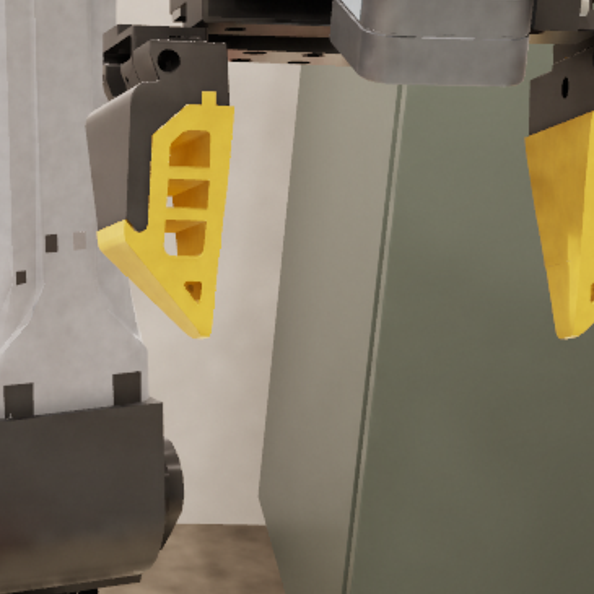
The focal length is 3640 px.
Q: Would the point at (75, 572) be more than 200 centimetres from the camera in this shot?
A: No
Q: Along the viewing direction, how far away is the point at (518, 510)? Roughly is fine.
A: 286 centimetres
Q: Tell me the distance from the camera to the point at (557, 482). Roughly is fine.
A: 286 centimetres
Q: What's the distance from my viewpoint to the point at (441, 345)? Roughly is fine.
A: 279 centimetres
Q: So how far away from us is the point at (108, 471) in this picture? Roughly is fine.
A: 122 centimetres
